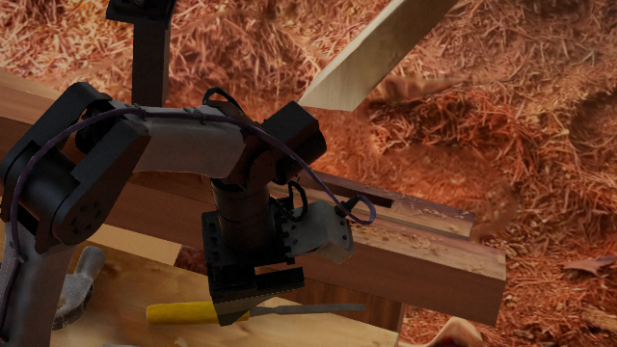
- pixel (253, 342) z-depth: 2.40 m.
- dist pixel (253, 342) to the yellow handled chisel at (174, 311): 0.09 m.
- excess range of pixel (86, 300) relative to pixel (20, 171): 0.42 m.
- range to the yellow handled chisel at (174, 311): 2.39 m.
- real distance the pale wooden post at (391, 25) to pixel (199, 343): 0.60 m.
